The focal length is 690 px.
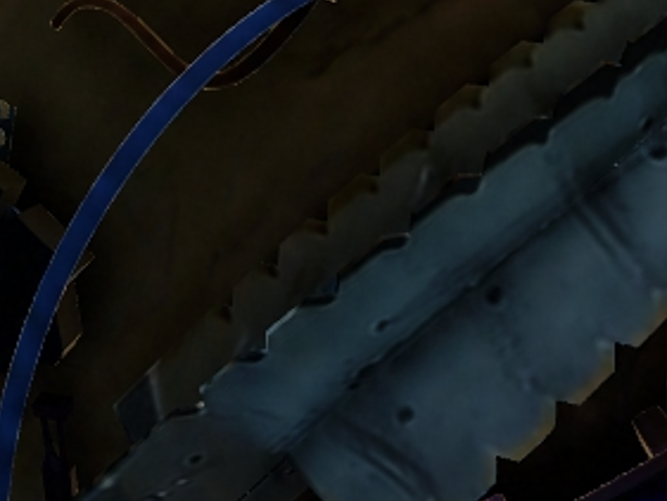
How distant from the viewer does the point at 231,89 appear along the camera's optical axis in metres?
0.092

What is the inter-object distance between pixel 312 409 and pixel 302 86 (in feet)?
0.140

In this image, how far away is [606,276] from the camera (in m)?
0.075

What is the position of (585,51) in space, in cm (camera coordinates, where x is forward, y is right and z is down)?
(8.3, 3.2, -2.7)

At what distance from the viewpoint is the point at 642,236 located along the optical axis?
0.245 ft

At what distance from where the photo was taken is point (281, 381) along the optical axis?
76 mm

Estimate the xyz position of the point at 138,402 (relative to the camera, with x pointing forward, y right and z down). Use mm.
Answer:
(103, -31, 23)

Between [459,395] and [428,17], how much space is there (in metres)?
0.049

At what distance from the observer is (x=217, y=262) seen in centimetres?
9.9

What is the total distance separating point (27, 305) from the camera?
9.2 centimetres

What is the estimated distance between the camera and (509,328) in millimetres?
79

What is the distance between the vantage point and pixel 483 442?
75 millimetres

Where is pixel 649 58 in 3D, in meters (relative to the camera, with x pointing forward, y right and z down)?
(0.067, 0.033, -0.022)

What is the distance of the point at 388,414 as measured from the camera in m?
0.083

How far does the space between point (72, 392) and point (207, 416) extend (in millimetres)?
44

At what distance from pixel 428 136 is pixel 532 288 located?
25 mm
